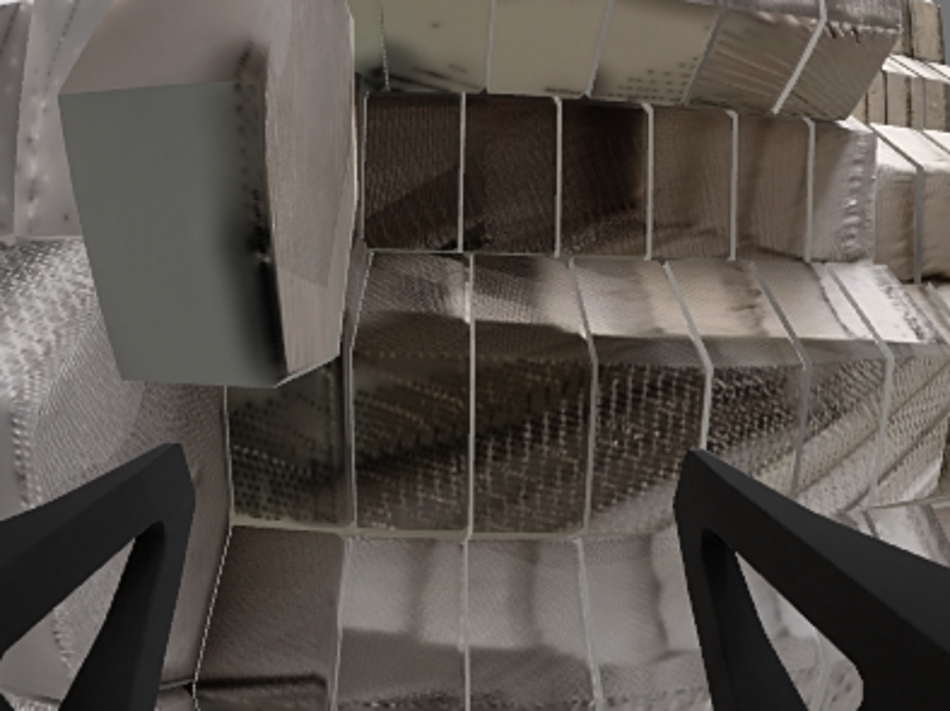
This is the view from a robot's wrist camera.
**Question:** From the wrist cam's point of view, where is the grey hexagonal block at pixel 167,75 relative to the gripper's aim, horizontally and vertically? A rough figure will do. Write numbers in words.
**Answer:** left by nine centimetres / up by six centimetres

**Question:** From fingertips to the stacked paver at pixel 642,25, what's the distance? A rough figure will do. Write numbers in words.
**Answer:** thirty-eight centimetres

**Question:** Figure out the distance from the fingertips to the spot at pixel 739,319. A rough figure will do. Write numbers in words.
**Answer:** thirty-seven centimetres

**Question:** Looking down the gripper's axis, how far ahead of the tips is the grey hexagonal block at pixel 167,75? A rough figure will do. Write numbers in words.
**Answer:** eleven centimetres

